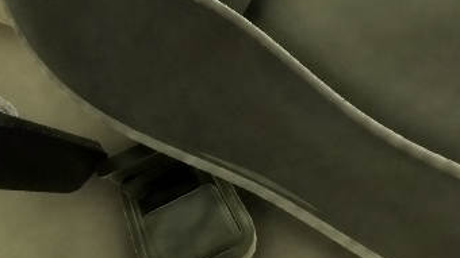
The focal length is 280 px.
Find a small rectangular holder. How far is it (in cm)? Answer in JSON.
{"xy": [187, 207], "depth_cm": 9.5}
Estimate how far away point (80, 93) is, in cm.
9.8
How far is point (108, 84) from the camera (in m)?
0.092
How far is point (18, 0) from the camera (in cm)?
9.7
